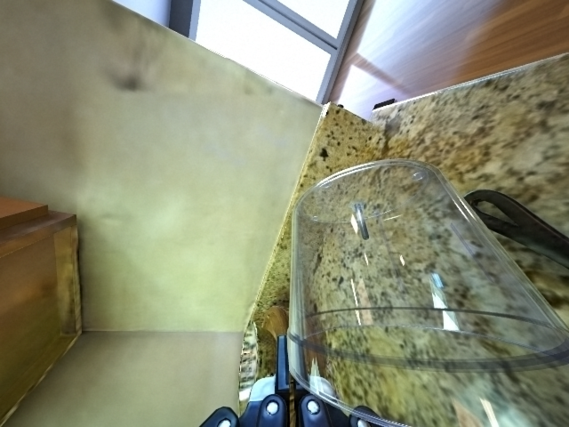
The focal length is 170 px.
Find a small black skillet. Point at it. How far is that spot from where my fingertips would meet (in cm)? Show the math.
Where the fingertips would meet: at (290, 348), depth ≈ 11.3 cm
Small black skillet: at (554, 244), depth ≈ 10.2 cm
Ahead = object depth − fingertip depth = 10.2 − 11.3 = -1.1 cm
Right of the fingertips ≈ 16.4 cm
Down from the fingertips ≈ -7.3 cm
Straight-line distance = √(ahead² + right² + down²) = √((-1.1)² + 16.4² + (-7.3)²) = 18.0 cm
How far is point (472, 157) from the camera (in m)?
0.17
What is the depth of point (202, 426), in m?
0.06
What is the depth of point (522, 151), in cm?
14.3
